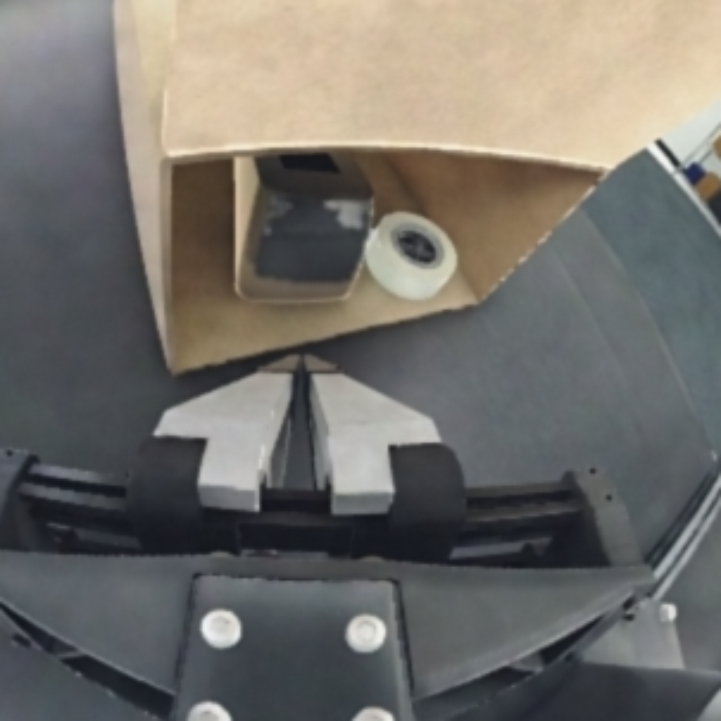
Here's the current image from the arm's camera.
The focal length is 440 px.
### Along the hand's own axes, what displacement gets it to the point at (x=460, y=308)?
Move 9.2 cm right, 1.7 cm down and 8.9 cm forward.

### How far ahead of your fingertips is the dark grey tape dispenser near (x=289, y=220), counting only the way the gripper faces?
Roughly 3.8 cm ahead of the tips.

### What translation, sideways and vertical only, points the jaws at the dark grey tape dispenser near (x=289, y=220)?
Slide 0.6 cm left and 4.6 cm up.

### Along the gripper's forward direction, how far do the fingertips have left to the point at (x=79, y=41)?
Roughly 26.1 cm ahead of the tips.

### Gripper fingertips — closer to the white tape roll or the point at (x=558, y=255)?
Pretty sure it's the white tape roll.

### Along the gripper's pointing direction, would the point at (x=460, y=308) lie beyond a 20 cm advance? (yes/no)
no

